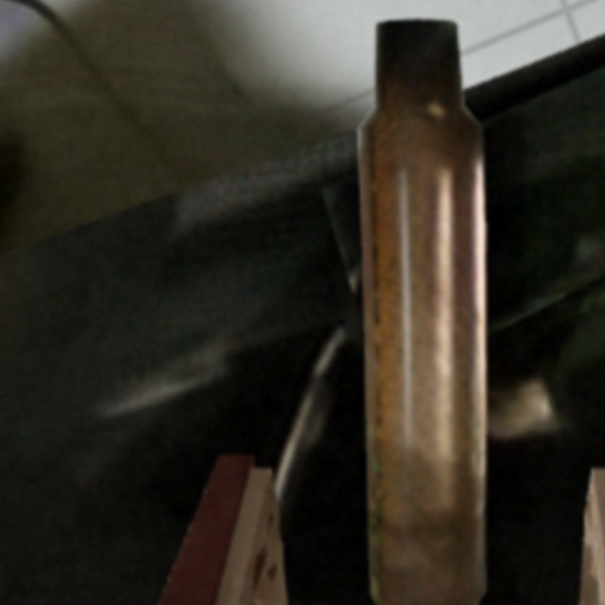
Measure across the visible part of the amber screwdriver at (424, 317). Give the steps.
Actual size ≈ 1.3 cm
Edges: (364, 317), (484, 317)
Apparent size = 484 − 364 = 120 px
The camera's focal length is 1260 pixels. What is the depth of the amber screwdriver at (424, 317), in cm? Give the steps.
Distance = focal length × actual size / apparent size = 1260 × 1.3 / 120 = 13.7 cm
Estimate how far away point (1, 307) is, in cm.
18.1
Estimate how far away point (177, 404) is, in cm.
16.2
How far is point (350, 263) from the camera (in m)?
0.150
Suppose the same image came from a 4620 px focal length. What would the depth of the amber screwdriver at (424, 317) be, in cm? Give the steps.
Distance = focal length × actual size / apparent size = 4620 × 1.3 / 120 = 50.0 cm
